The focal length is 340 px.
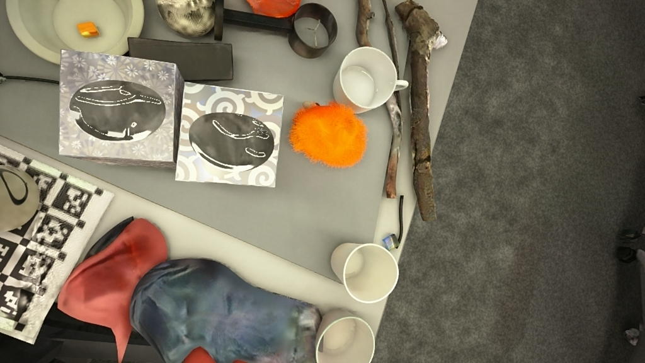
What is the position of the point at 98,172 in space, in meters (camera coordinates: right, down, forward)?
(-0.310, -0.012, 0.468)

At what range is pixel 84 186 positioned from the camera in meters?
0.467

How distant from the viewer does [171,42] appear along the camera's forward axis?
0.448 metres

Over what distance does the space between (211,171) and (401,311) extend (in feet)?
3.918

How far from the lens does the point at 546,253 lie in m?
1.522

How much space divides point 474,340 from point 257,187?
4.391 feet

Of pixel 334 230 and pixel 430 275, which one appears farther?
pixel 430 275

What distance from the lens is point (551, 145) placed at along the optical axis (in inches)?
61.46

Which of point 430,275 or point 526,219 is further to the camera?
point 526,219

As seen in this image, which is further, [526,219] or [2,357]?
[526,219]

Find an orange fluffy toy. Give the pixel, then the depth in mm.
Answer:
(340, 137), 462 mm

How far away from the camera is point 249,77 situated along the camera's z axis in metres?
0.522

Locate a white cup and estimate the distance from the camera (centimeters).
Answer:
(357,269), 54.0 centimeters

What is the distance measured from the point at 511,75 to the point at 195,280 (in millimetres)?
1608

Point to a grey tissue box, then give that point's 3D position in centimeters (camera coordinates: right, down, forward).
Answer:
(211, 149), at (-12.3, -3.5, 37.6)

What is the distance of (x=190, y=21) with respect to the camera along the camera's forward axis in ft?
1.498

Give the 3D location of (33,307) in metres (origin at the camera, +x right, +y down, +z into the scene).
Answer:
(-0.382, 0.166, 0.445)

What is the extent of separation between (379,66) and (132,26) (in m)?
0.353

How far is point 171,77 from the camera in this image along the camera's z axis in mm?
375

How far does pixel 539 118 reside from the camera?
5.099 ft
